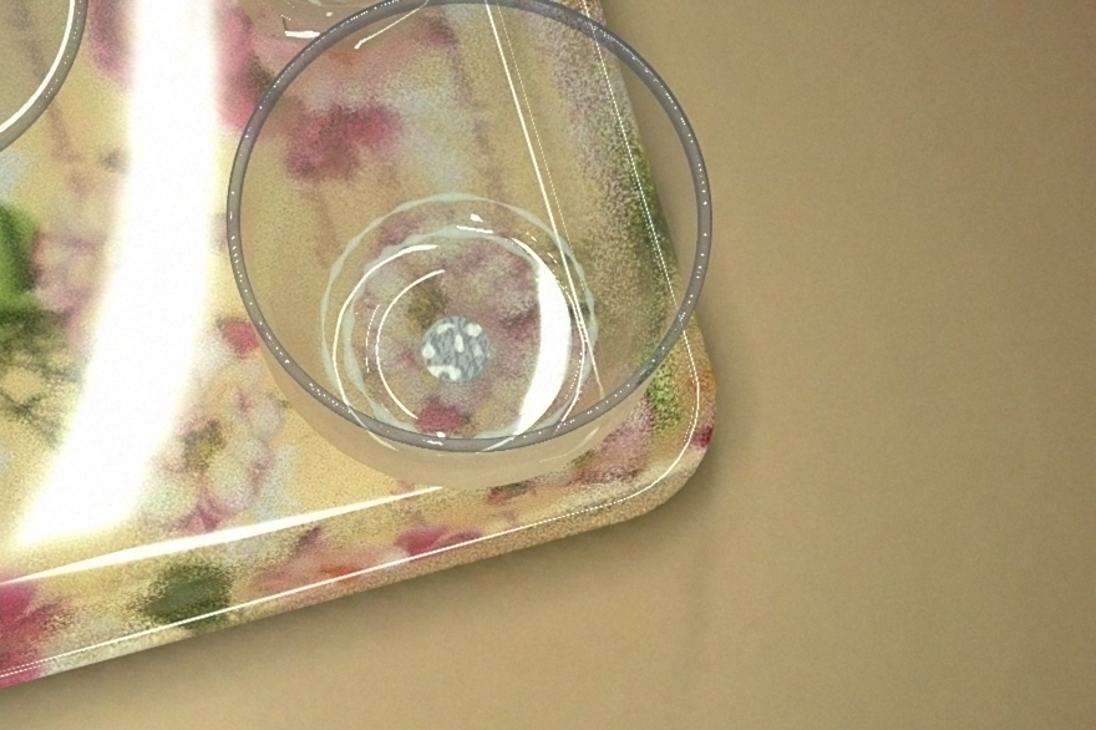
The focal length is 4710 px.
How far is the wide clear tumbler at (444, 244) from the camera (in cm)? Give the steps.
Real size ~ 8.4 cm
Edges: (228, 244), (711, 244)
Size in pixels = 711 - 228 = 483 px
Depth = focal length * real size / size in pixels = 4710 * 8.4 / 483 = 81.9 cm
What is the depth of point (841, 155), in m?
0.917
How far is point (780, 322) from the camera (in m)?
0.908
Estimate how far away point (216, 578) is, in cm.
88.6
